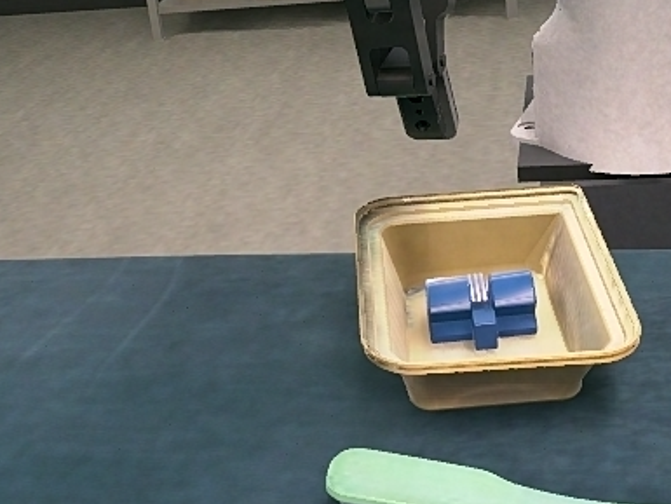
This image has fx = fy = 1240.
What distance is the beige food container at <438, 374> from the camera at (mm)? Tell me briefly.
Around 581 millimeters.
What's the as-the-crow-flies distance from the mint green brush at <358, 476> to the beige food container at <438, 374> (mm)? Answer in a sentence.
It's about 79 millimeters.
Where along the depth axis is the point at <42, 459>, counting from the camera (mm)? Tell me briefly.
Maybe 606 millimeters.
